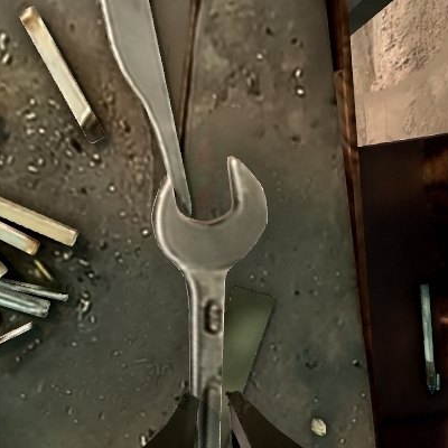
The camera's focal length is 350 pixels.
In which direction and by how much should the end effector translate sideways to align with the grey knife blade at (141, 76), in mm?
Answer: left: 32 millimeters
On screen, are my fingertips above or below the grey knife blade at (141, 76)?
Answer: below
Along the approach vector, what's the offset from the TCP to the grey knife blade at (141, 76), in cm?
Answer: 5.9 centimeters
